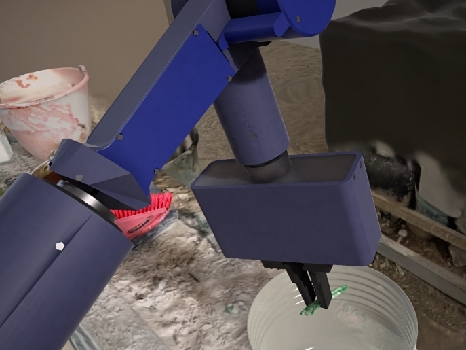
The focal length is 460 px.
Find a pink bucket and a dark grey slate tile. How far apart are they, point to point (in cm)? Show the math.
Pink bucket: pixel (46, 100), depth: about 102.1 cm
Dark grey slate tile: pixel (172, 214), depth: about 89.4 cm
Offset across the image: about 39.4 cm
Depth offset = 102.1 - 89.4 = 12.7 cm
Straight-line distance = sqrt(offset across the image^2 + depth offset^2) = sqrt(39.4^2 + 12.7^2) = 41.4 cm
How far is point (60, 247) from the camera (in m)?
0.199
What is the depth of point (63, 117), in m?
1.075
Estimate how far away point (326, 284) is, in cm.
44.8
